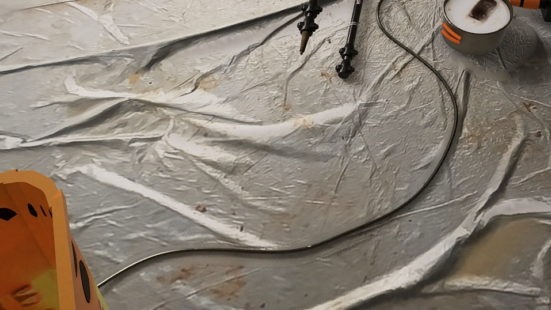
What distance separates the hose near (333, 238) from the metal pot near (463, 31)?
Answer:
It's about 46.1 cm.
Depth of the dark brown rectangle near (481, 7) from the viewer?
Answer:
The depth is 127.6 cm.
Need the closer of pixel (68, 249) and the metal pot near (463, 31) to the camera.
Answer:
That's pixel (68, 249).
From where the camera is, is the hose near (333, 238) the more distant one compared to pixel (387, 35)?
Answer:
no
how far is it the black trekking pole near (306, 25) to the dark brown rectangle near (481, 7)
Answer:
Roughly 36.0 cm in a straight line.
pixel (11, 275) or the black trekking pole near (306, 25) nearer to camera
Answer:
Pixel (11, 275) is closest.
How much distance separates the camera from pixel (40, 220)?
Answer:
76.2 cm from the camera.
